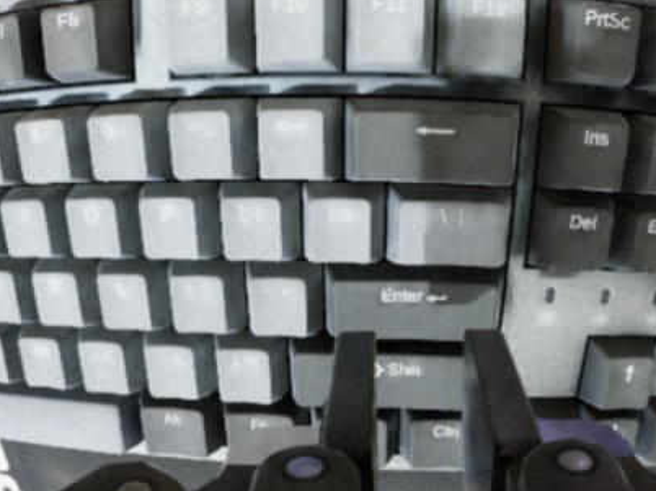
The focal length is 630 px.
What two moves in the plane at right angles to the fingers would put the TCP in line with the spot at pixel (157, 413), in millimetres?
left by 66mm and down by 29mm
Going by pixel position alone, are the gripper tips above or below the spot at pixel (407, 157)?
below
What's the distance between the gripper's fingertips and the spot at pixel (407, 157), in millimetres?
approx. 45mm
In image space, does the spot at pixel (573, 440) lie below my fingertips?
yes
